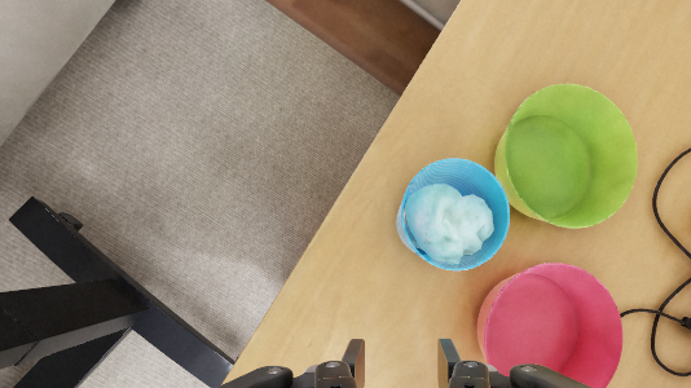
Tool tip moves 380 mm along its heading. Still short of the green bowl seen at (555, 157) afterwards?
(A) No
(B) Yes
(A)
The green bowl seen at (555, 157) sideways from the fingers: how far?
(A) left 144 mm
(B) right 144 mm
(B)
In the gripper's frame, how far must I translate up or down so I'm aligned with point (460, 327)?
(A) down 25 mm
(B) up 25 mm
(A)
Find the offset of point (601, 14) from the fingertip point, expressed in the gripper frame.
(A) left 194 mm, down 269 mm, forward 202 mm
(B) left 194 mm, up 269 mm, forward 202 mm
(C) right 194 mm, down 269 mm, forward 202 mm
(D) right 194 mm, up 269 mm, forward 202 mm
(D)
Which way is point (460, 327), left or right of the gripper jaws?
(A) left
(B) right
(B)
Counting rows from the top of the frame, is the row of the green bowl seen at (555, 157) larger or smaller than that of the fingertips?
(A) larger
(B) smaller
(B)
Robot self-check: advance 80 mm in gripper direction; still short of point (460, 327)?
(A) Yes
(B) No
(A)
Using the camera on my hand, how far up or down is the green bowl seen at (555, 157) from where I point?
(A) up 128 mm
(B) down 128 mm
(A)
